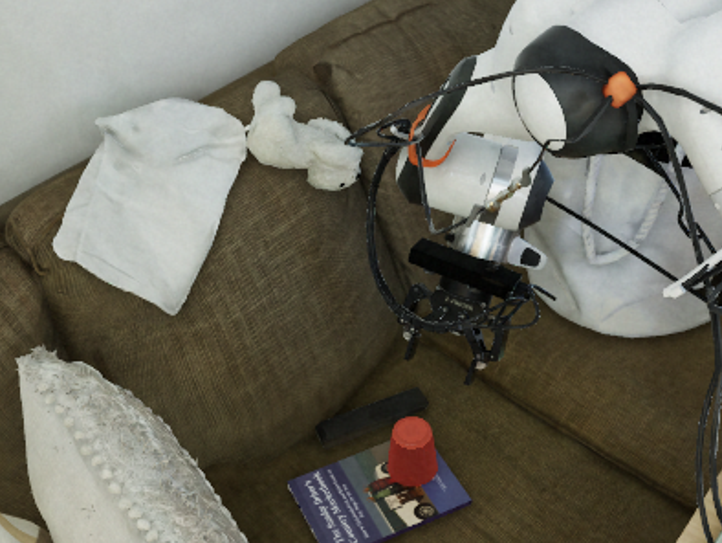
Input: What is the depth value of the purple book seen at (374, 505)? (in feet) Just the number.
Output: 4.5
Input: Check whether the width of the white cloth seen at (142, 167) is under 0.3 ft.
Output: no
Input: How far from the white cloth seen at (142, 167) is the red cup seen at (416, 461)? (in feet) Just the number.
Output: 1.8
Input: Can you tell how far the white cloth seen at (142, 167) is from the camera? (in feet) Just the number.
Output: 4.3
